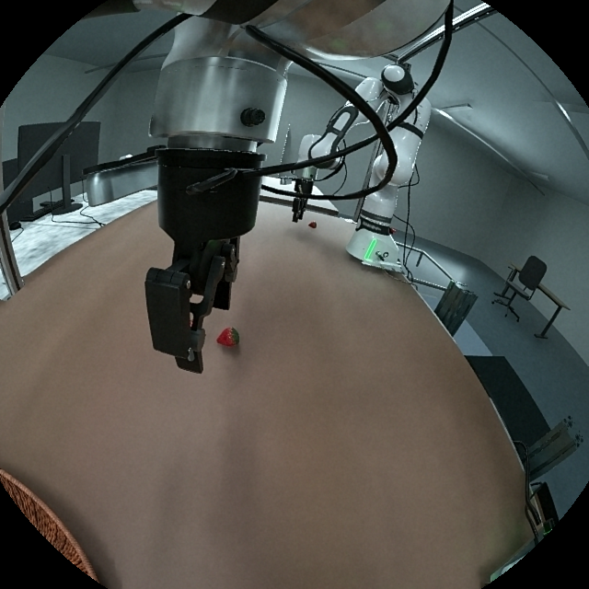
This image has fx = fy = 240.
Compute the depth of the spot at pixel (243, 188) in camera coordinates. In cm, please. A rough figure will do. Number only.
13

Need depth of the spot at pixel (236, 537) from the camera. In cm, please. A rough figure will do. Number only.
15

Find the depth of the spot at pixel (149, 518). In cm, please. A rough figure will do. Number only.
14

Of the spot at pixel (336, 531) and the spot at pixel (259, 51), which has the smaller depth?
spot at pixel (259, 51)

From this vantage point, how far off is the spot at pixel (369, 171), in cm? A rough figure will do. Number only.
125

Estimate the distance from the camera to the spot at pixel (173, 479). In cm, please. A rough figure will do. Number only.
19

